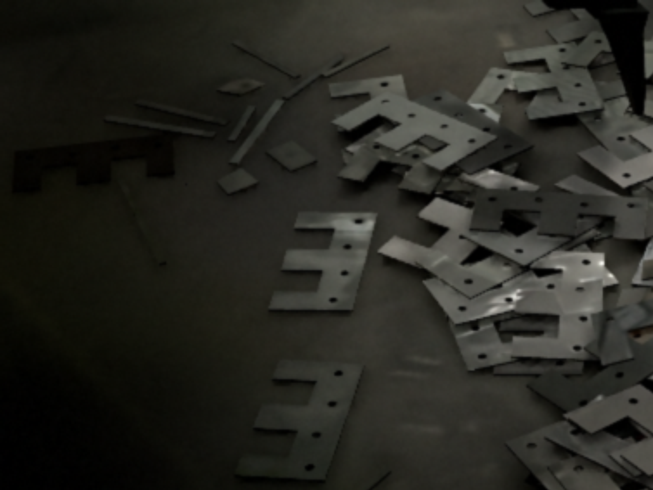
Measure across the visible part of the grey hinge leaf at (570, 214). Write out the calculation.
Real size ≈ 10.2 cm
Opposite edges: (472, 209), (645, 219)
Size in pixels = √((645 - 472)² + (219 - 209)²) = 173 px
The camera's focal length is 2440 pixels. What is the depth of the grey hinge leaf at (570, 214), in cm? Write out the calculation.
Depth = focal length × real size / size in pixels = 2440 × 10.2 / 173 = 143.9 cm
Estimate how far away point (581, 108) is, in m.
1.544
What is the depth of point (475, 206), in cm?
144.6
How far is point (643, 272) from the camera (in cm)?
138.2
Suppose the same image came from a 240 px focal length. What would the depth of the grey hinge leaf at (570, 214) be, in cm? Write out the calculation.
Depth = focal length × real size / size in pixels = 240 × 10.2 / 173 = 14.2 cm
